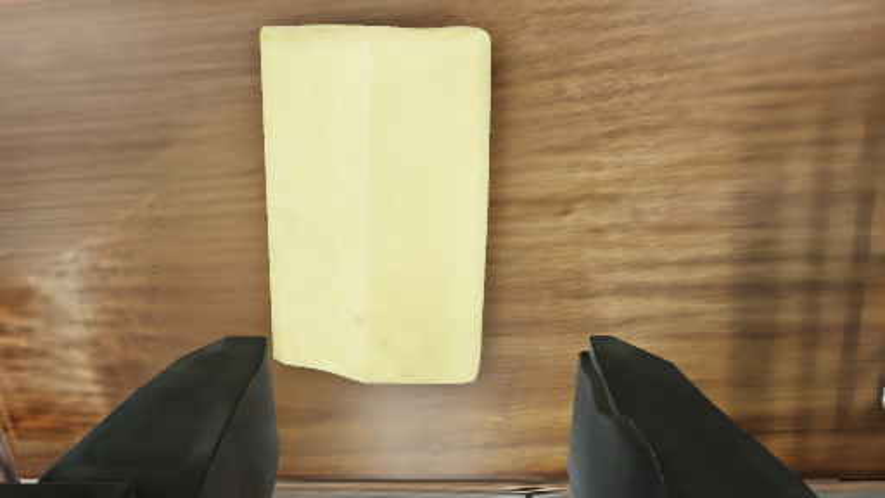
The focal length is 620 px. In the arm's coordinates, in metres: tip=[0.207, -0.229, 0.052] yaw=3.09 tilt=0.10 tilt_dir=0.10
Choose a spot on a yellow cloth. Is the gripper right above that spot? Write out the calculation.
Yellow cloth: pixel (384, 301)
Going straight down, the gripper lands at: (462, 231)
Gap right in the picture ≈ -0.023 m
Gap up in the picture ≈ -0.021 m
Picture right, in the arm's axes = (cos(yaw), sin(yaw)) = (cos(3.09), sin(3.09)) = (-0.999, 0.052)
Picture up, in the arm's axes = (-sin(yaw), cos(yaw)) = (-0.052, -0.999)
Move = gap right × picture right + gap up × picture up = -0.023 × (-0.999, 0.052) + (-0.021) × (-0.052, -0.999) = (0.024, 0.020) m
Target = tip + move = (0.207, -0.229) + (0.024, 0.020) = (0.231, -0.209) m
Distance to move = √(0.024² + 0.020²) = 0.031 m
Lined up (within 0.02 m)? 0.031 ≥ 0.02, so no
